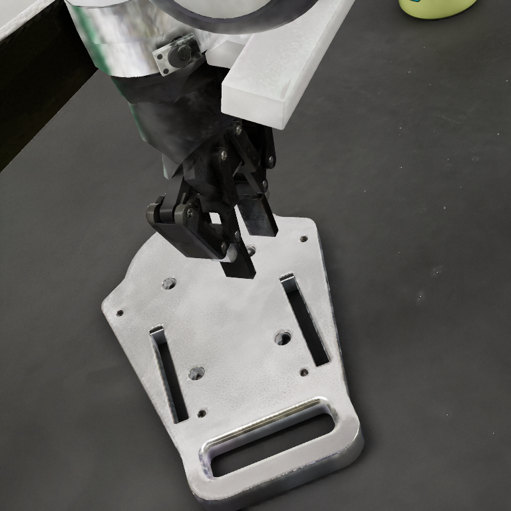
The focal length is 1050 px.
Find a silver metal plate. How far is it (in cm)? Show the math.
Position in the image: (253, 392)
Opposite edges: (145, 391), (334, 316)
Apparent size = √((334 − 145)² + (391 − 316)²) = 203 px
Real size ≈ 15.4 cm
Distance = focal length × real size ÷ apparent size = 1050 × 15.4 ÷ 203 = 79.7 cm
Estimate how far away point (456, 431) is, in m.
0.723
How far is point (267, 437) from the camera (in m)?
0.761
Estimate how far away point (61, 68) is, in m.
1.720
